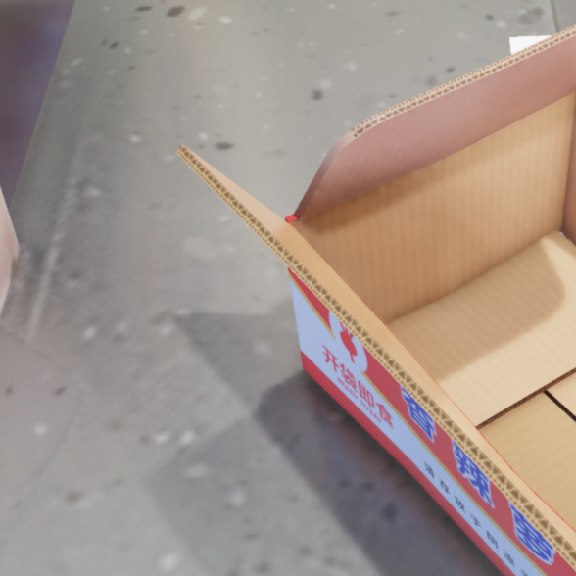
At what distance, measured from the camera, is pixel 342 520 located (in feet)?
2.228

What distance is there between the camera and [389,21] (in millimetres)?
1026

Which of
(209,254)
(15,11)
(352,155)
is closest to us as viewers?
(352,155)

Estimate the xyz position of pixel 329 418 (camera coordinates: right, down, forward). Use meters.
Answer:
(0.025, 0.078, 0.730)

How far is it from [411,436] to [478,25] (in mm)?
476

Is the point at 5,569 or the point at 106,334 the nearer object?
the point at 5,569

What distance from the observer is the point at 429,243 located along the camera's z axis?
74.1 centimetres

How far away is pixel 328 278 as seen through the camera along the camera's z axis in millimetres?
578

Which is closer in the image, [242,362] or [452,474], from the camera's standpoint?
[452,474]

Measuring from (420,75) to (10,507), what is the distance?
18.64 inches

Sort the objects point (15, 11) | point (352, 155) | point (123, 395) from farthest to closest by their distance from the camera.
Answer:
1. point (15, 11)
2. point (123, 395)
3. point (352, 155)

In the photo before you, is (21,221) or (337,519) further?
(21,221)

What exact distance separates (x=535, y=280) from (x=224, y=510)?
24.9 centimetres

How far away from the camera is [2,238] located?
82.3 cm

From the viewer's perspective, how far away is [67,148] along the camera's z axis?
93.8cm

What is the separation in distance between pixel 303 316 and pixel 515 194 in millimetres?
163

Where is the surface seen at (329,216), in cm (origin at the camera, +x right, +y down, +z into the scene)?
(2.3, -4.0, 68.5)

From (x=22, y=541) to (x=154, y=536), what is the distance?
0.074 meters

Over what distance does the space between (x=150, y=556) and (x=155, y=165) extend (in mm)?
340

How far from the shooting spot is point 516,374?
72.6cm

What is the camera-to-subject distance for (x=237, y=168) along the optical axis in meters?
0.903

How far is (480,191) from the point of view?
74.1cm

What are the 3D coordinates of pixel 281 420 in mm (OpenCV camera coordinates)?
(-4, 79, 732)
